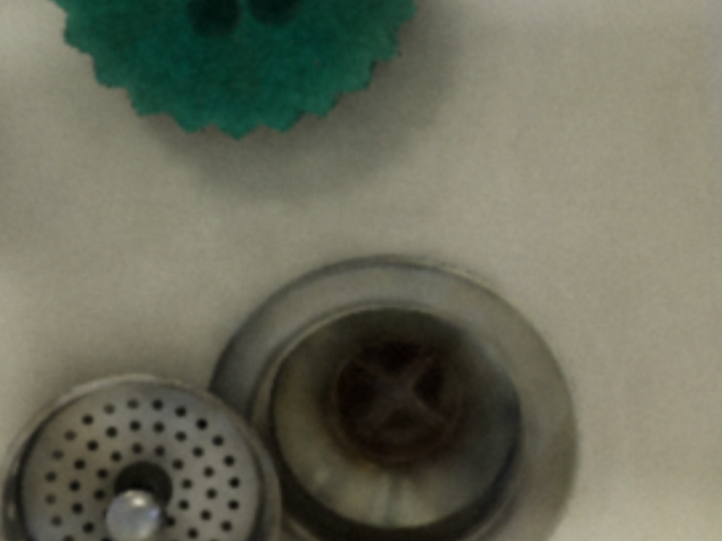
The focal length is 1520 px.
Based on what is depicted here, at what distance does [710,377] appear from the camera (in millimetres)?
446

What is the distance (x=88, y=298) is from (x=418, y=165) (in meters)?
0.11

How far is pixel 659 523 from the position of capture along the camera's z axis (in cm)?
46.0

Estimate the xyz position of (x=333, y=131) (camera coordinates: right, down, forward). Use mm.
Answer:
(-8, -40, 443)

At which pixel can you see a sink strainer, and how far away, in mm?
(118,502), 430 mm

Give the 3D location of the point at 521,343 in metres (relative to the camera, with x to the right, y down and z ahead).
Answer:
(0.048, 0.022, 0.455)

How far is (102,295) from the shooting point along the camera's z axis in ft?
1.50

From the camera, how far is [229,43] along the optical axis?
15.71 inches

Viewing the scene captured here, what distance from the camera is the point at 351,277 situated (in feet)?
1.49

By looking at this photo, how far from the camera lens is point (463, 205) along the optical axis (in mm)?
447

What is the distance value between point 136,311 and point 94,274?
0.055ft

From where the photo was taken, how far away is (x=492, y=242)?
0.45m

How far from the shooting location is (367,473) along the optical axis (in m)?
0.51
